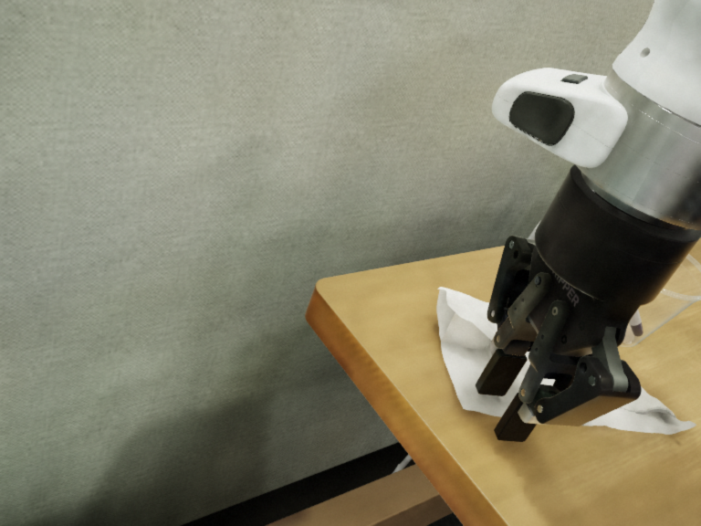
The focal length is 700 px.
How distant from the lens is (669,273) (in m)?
0.36

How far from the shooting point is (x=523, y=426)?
439mm

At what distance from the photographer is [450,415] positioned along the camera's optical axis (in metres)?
0.47

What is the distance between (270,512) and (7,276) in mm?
640

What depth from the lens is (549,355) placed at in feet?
1.31

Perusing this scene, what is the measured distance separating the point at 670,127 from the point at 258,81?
30.1 cm

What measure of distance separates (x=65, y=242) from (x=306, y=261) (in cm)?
23.0

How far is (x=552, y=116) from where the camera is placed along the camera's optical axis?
0.35 metres

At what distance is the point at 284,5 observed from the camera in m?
0.49

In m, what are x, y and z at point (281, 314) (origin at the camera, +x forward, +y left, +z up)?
(0.687, 0.068, -0.051)

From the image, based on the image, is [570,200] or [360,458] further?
[360,458]

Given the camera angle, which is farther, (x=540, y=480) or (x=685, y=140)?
(x=540, y=480)

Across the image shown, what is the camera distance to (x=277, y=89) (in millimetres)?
527

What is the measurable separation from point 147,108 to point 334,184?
19.6 cm

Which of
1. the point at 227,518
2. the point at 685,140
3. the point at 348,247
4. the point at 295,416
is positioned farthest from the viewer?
the point at 227,518

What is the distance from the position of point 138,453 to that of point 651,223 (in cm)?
53.5

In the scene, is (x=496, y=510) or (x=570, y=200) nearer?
(x=570, y=200)

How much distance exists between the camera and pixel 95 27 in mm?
423

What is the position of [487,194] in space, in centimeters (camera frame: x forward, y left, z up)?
(77.1, -15.2, 7.6)

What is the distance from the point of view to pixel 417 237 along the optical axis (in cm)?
74.3

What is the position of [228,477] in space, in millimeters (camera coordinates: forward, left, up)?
(806, 140, -247)

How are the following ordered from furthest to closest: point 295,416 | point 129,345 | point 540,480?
1. point 295,416
2. point 129,345
3. point 540,480

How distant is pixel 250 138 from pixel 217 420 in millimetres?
328
